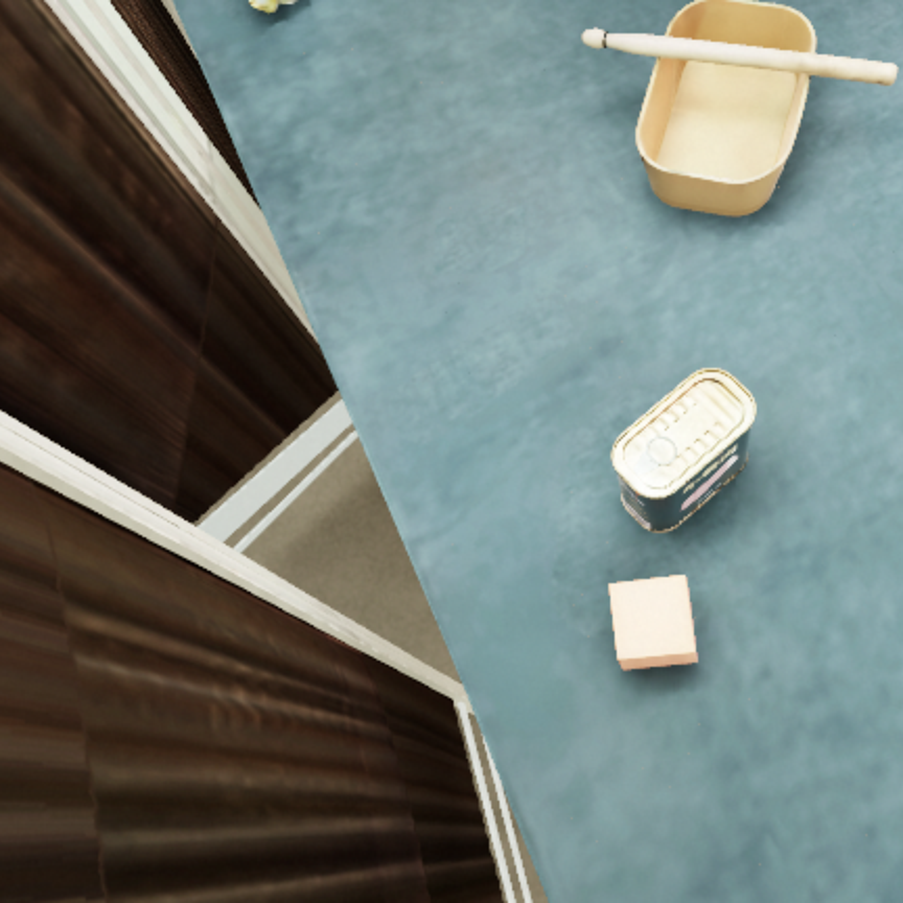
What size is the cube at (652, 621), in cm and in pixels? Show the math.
Physical size ≈ 5.9 cm
Endpoints: (647, 579), (658, 666)
Apparent size = sqrt((658 - 647)^2 + (666 - 579)^2) = 88 px
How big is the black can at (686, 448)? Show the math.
Physical size ≈ 11.9 cm
Endpoints: (623, 503), (750, 393)
Apparent size = sqrt((750 - 623)^2 + (503 - 393)^2) = 168 px
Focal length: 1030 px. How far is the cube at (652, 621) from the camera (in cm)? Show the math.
Distance = focal length * physical size / apparent size = 1030 * 5.9 / 88 = 69.1 cm
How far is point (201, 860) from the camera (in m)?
0.482
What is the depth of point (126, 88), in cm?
82.4
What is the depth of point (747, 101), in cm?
83.2
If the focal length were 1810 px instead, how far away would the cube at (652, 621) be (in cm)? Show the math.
Distance = focal length * physical size / apparent size = 1810 * 5.9 / 88 = 121.4 cm
